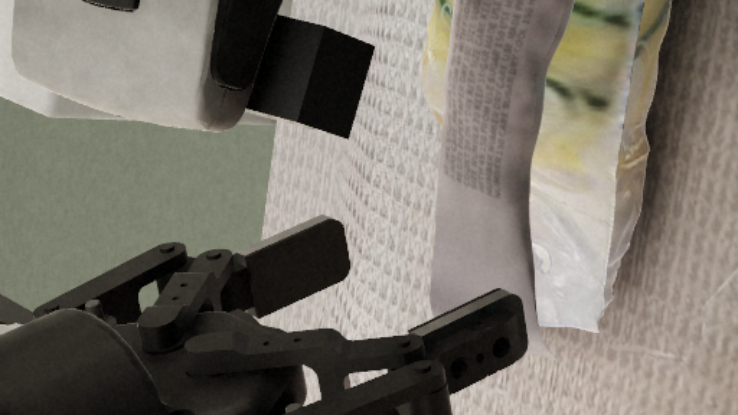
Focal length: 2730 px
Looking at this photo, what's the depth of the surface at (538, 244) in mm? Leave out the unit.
1034
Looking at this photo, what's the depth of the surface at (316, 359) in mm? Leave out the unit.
785
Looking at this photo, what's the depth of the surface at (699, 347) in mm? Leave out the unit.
1002
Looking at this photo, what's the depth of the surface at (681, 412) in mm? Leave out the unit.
1010
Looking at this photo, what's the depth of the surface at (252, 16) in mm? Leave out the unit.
676
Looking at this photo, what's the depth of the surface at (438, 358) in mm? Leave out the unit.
788
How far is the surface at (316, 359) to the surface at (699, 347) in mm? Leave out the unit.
257
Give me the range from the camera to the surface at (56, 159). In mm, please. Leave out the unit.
2662
